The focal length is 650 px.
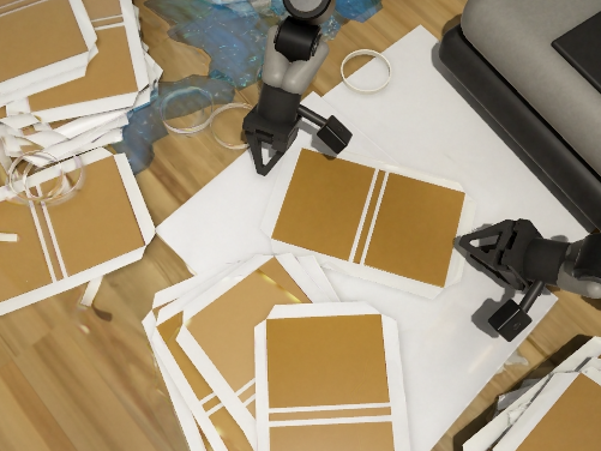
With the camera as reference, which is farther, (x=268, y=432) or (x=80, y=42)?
(x=80, y=42)

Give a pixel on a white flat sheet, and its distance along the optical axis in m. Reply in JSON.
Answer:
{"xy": [314, 269], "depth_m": 0.916}

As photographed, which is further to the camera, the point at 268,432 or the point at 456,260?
the point at 456,260

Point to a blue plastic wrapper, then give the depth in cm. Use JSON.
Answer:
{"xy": [142, 126], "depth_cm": 100.7}

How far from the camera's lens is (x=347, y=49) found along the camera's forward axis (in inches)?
42.49

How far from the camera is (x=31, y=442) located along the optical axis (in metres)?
0.83

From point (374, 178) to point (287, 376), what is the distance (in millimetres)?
325

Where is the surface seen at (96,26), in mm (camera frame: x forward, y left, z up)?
(1000, 312, 303)

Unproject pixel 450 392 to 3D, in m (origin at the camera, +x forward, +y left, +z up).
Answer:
(0.866, -0.198, -0.221)

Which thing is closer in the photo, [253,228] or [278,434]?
[278,434]

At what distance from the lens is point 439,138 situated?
3.330ft

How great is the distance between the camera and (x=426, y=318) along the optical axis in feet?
2.96

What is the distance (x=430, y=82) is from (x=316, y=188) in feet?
0.89

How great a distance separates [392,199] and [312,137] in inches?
6.24

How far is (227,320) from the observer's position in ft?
2.89

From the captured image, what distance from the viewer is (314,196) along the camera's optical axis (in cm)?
96.7

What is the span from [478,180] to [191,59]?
0.50m

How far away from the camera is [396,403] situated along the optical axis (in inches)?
33.14

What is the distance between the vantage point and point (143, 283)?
916mm
